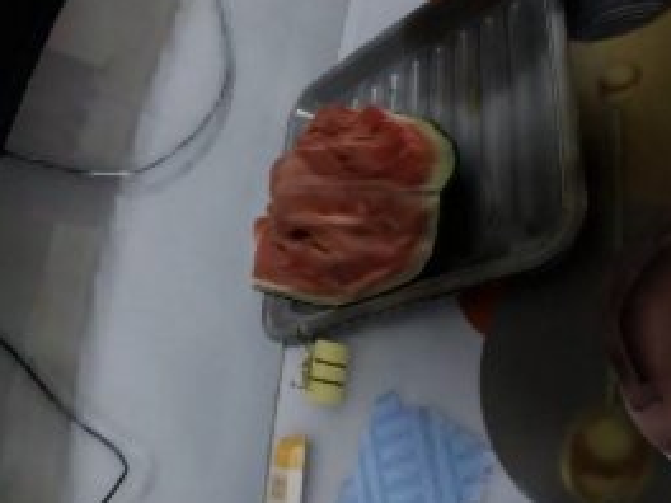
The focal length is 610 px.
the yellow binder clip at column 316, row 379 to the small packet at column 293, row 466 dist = 8.8 cm
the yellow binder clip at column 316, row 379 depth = 49.0 cm
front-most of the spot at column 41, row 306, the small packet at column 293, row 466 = The small packet at column 293, row 466
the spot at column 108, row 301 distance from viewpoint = 64.5 cm
